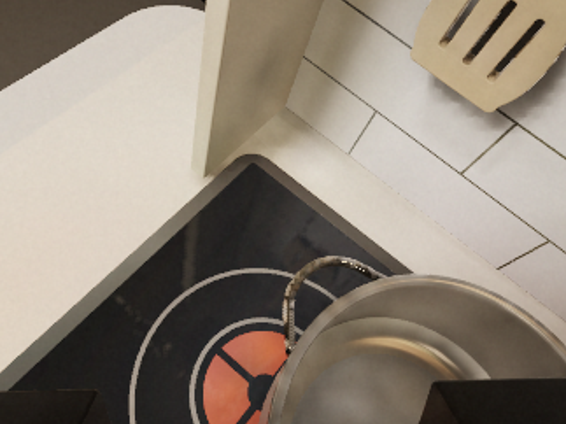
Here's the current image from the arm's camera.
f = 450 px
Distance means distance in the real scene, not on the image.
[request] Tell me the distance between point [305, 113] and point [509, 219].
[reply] 11.5 cm.
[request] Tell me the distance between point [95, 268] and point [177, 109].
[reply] 9.7 cm.
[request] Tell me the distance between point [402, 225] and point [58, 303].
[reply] 16.9 cm.
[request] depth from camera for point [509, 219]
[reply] 21.8 cm.
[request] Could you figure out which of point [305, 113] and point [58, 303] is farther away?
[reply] Point [305, 113].
